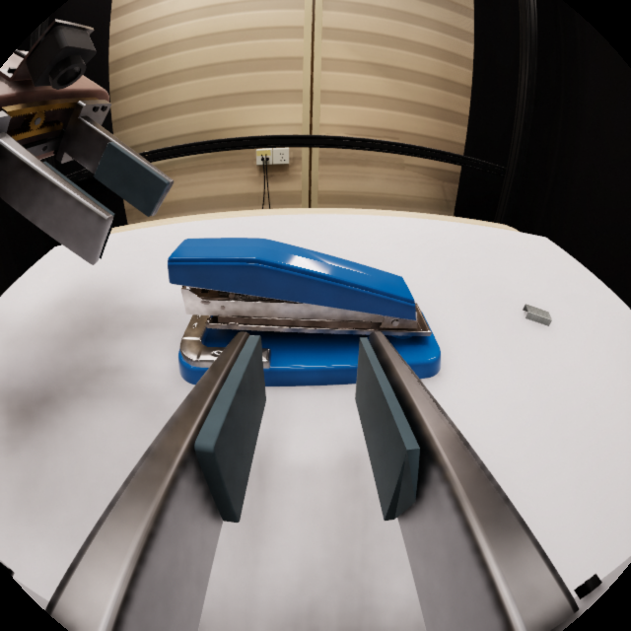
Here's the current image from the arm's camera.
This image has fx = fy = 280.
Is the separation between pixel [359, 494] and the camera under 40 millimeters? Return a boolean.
false
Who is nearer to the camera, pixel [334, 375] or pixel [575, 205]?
pixel [334, 375]
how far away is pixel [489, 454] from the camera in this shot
about 92 millimeters
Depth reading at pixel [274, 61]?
about 881 millimeters
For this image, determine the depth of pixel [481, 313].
about 171 millimeters
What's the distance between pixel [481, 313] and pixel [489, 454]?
about 108 millimeters
